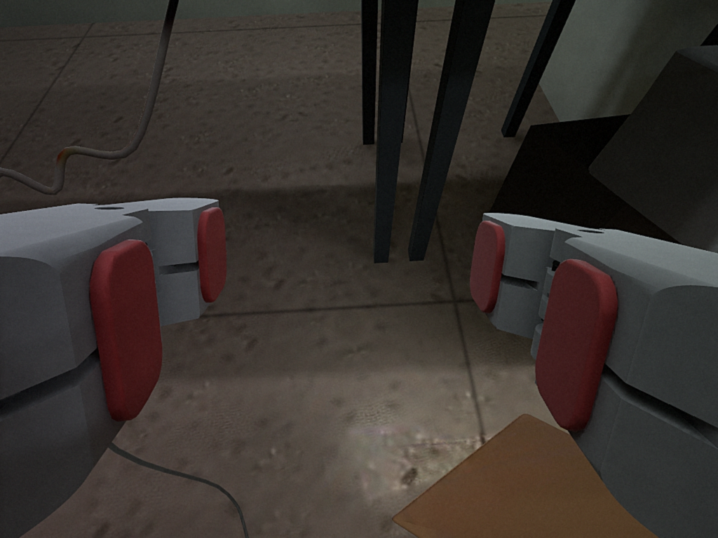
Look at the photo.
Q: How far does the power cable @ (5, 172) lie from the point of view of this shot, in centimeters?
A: Roughly 23 cm.
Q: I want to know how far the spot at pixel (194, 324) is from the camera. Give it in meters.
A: About 0.89 m.
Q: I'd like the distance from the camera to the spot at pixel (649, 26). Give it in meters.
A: Around 0.87 m.
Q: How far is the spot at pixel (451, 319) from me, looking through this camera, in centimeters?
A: The camera is 88 cm from the spot at pixel (451, 319).
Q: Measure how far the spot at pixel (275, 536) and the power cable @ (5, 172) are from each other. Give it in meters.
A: About 0.72 m, straight-line.
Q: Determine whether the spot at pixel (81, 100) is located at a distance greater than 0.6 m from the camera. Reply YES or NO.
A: YES.
